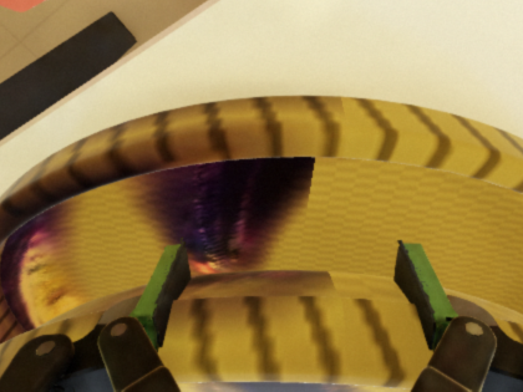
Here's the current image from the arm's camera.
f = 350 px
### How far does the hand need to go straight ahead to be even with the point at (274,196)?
55 millimetres

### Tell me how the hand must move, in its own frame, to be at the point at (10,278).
Left by 186 millimetres / down by 69 millimetres / forward by 47 millimetres

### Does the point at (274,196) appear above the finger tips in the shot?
Yes

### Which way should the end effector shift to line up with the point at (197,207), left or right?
Left

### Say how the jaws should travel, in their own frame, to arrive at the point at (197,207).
Left by 58 millimetres / down by 18 millimetres / forward by 57 millimetres

